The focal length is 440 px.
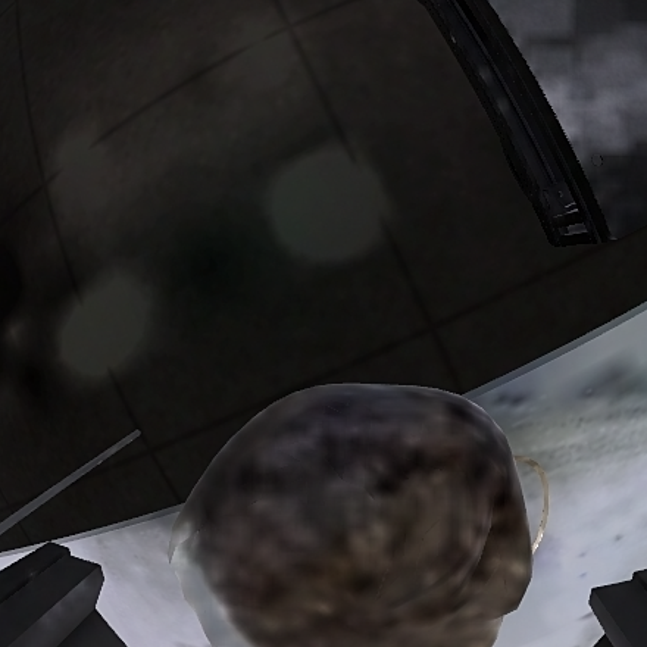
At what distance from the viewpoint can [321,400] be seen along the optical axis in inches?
2.91

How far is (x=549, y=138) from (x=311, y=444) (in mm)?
329

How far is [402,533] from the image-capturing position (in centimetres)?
5.9

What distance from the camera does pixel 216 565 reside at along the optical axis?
66 millimetres

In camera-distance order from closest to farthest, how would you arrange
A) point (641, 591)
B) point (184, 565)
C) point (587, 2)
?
point (641, 591), point (184, 565), point (587, 2)

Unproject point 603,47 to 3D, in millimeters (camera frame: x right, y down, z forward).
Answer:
(209, -215, 245)

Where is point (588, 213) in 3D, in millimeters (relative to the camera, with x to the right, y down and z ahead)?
(207, -86, 296)

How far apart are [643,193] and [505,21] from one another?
0.169 metres

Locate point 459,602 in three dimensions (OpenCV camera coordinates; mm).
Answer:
(20, 45, 59)

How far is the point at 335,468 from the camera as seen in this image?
0.062 meters

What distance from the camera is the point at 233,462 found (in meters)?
0.071

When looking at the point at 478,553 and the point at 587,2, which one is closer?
the point at 478,553

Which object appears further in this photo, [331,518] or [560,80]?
[560,80]

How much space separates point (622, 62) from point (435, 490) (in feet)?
1.183

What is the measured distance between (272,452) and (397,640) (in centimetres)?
3.8

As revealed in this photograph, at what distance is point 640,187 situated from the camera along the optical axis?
25.6cm

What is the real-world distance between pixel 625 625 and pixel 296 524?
0.157 ft

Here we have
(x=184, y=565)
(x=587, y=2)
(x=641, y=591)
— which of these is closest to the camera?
(x=641, y=591)

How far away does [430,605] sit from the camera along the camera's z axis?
5.7cm

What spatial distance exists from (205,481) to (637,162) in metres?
0.343

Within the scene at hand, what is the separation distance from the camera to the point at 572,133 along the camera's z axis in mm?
261

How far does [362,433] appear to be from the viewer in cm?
6.6
